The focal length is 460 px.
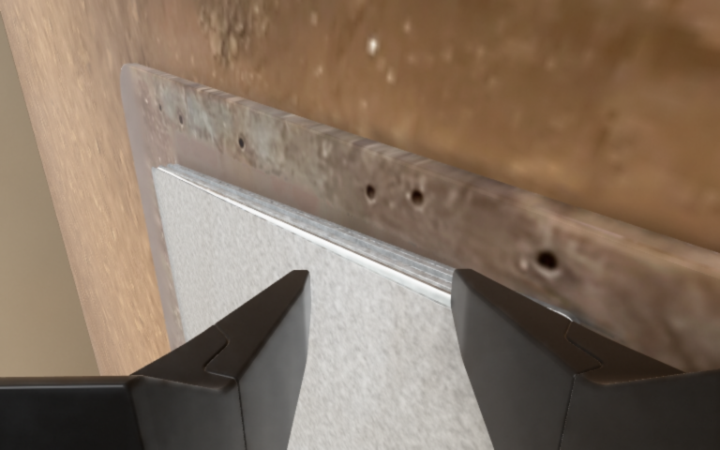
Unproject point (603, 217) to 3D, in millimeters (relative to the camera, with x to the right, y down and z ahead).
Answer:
(61, -2, 115)

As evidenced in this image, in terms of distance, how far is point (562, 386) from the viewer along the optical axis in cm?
6.3

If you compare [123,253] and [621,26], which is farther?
[123,253]

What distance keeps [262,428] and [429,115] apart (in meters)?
0.12

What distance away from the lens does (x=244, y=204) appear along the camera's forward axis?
9.17 inches

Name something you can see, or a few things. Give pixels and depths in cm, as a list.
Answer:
- light grey panel (399, 265): 14.9 cm

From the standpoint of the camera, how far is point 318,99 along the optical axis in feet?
0.67

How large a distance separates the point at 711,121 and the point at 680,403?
0.253 feet

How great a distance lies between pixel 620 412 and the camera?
52mm

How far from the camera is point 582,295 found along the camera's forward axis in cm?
11.6

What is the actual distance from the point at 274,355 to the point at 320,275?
0.11 meters

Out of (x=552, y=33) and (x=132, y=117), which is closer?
(x=552, y=33)

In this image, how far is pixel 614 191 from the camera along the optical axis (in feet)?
0.37

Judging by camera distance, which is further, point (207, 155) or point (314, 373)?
point (207, 155)

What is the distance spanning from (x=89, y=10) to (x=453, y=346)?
0.56m

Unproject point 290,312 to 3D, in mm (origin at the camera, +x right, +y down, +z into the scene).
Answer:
(-13, 16, 84)

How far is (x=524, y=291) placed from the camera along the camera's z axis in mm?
129

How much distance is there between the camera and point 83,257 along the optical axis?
1233 millimetres
